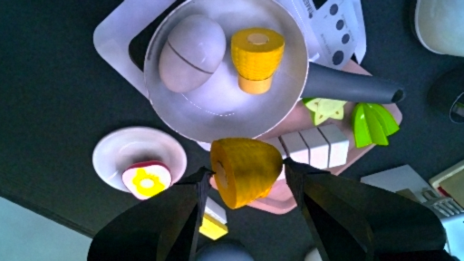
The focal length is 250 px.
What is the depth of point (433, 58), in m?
0.28
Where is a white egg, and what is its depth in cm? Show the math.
Pixel: (178, 71)
Opposite edges: (159, 58), (199, 86)
Apparent span = sqrt((199 - 159)^2 + (86 - 58)^2) = 49 px
Physical span ≈ 3.2 cm
Distance from the camera = focal length * physical span / apparent span = 250 * 3.2 / 49 = 16.3 cm
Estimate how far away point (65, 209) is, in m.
0.33
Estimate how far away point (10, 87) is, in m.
0.23
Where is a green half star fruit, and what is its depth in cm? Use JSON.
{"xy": [375, 119], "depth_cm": 27.0}
